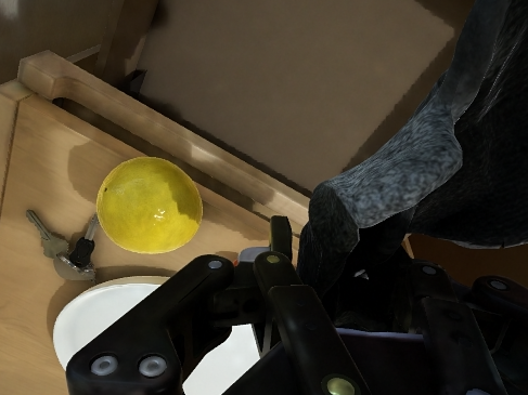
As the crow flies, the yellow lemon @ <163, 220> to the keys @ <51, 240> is 153 mm.
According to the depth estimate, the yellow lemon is 233 mm from the camera.
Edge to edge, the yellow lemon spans 67 mm.
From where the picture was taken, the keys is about 330 mm away.
